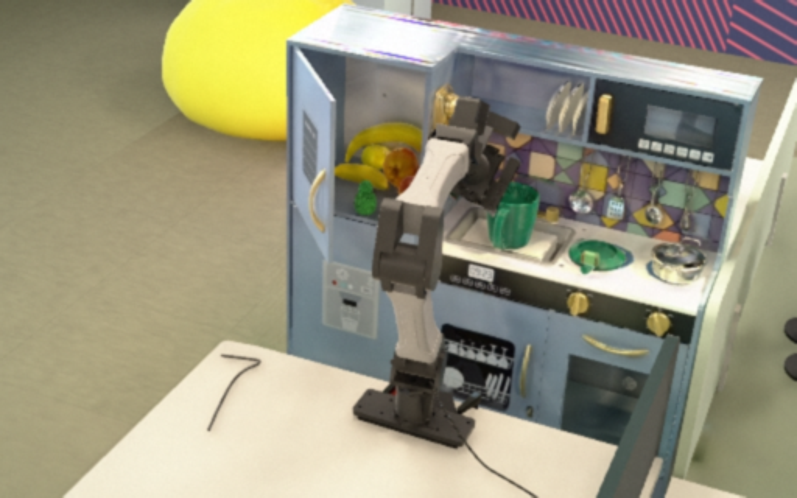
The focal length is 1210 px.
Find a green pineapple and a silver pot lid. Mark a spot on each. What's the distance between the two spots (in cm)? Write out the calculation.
Green pineapple: at (366, 204), depth ≈ 227.2 cm
Silver pot lid: at (688, 252), depth ≈ 219.2 cm
Offset in the image plane ≈ 59.1 cm
Depth offset = 227.2 − 219.2 = 8.0 cm
Straight-line distance = √(offset in the image plane² + depth offset²) = √(59.1² + 8.0²) = 59.6 cm
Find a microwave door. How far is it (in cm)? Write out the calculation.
Location: (665, 111)
Opposite edges: (593, 110), (737, 137)
Size in the image = √((737 − 593)² + (137 − 110)²) = 147 px
Actual size ≈ 25.1 cm
Distance from the camera = focal length × actual size / size in the image = 1210 × 25.1 / 147 = 206.6 cm
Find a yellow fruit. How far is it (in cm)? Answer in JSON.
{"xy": [368, 171], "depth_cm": 238.0}
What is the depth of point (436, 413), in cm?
203.7
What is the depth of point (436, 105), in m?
2.14
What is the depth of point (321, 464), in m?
1.94
